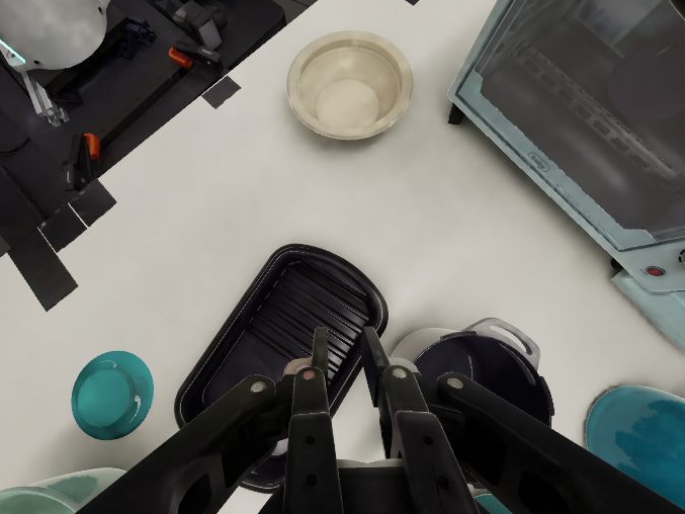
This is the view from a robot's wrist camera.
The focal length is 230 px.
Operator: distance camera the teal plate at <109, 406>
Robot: Approximately 0.227 m
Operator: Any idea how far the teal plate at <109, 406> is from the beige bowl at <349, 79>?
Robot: Approximately 0.519 m
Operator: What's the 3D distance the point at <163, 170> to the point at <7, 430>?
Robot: Approximately 0.368 m
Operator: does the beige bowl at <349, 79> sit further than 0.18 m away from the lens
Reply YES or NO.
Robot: YES
